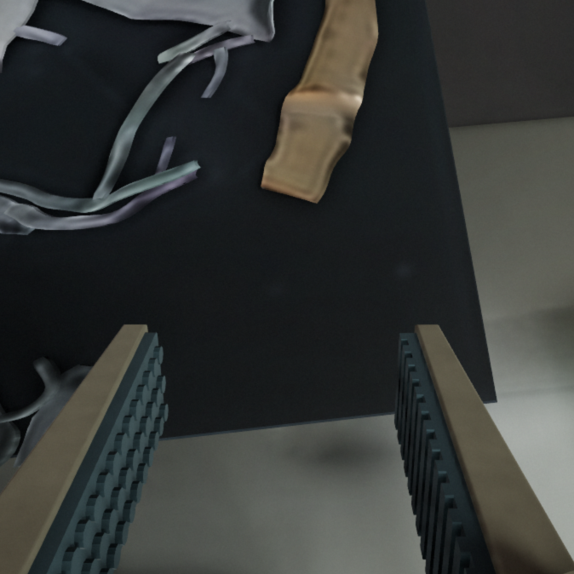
**Question:** closest to cam between the tan strip seen at <313, 111> and pixel <281, 487>?
**Answer:** The tan strip seen at <313, 111>

**Question:** What's the distance to pixel <427, 192> from the camera position?
**Answer:** 290 millimeters

**Question:** depth check: pixel <236, 169> vs pixel <515, 393>, which is farther
**Answer:** Pixel <515, 393>

**Question:** How far does pixel <553, 469> lie from the point of view of this shot?
**Answer:** 996 millimeters

